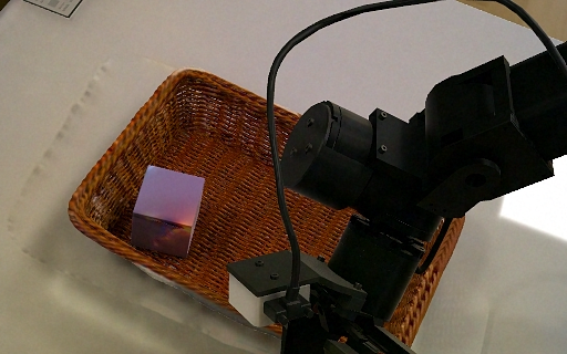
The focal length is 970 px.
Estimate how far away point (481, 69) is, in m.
0.62
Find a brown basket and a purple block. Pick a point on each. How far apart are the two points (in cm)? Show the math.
Brown basket: at (145, 124), depth: about 97.4 cm
Purple block: at (153, 227), depth: about 91.3 cm
Offset in the image plane: about 10.1 cm
Depth offset = 97.4 - 91.3 = 6.1 cm
Distance = sqrt(offset in the image plane^2 + depth offset^2) = sqrt(10.1^2 + 6.1^2) = 11.8 cm
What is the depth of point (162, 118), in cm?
101.3
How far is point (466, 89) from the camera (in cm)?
62.0
